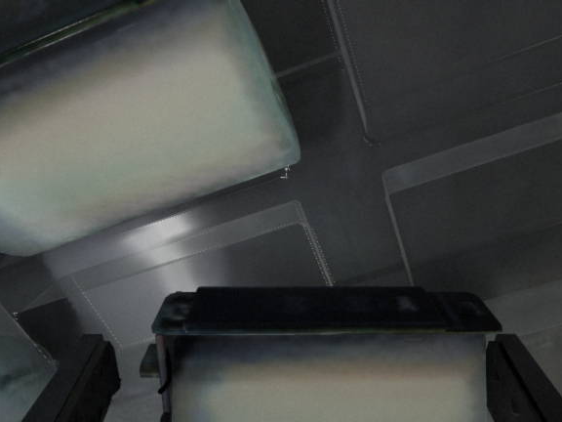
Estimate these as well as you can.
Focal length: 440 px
Depth of the spot at pixel x=157, y=102 from the viewer (cm)? About 7.4 centimeters.
Estimate the distance that separates the spot at pixel x=510, y=358 and the spot at pixel x=283, y=308. I need it in cm. About 5.0 centimeters.
If I'm looking through this camera, how far away is the spot at pixel x=259, y=151 (cm)? About 8.4 centimeters.
